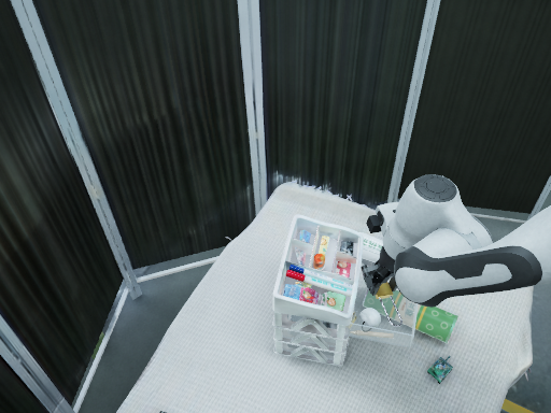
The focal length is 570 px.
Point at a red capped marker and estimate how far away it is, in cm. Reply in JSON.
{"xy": [328, 285], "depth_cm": 115.7}
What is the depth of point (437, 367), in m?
1.242
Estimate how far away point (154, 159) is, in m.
1.773
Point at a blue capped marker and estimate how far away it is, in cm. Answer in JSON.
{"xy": [312, 274], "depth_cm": 116.4}
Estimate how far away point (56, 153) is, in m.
1.553
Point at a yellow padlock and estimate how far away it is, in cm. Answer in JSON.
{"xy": [382, 295], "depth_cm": 119.9}
